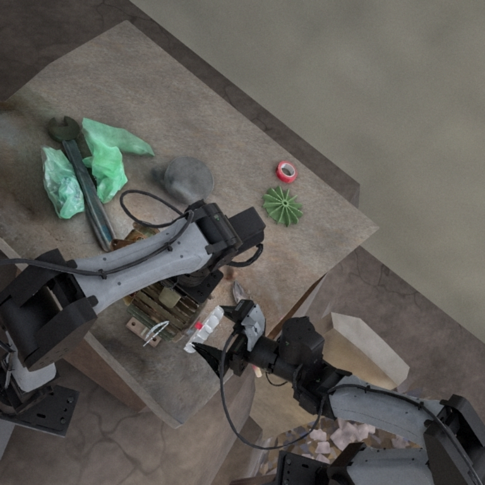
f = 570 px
Input: So which is further, the green plastic bag at (110, 144) or the white impeller at (209, 319)? Reply in plain English.
Output: Farther: the green plastic bag
Input: Looking at this photo, is the red tape roll at (280, 177) or the wrench at (91, 198) farther from where the picture was taken? Reply in plain English.
Output: The red tape roll, by depth.
Input: 0.04 metres: is the red tape roll at (280, 177) wider than that?
Output: yes
Input: How far does the red tape roll at (280, 177) sit from the white impeller at (209, 319), in m? No need to be exact. Reply in plain English.
Output: I'd say 0.5 metres.
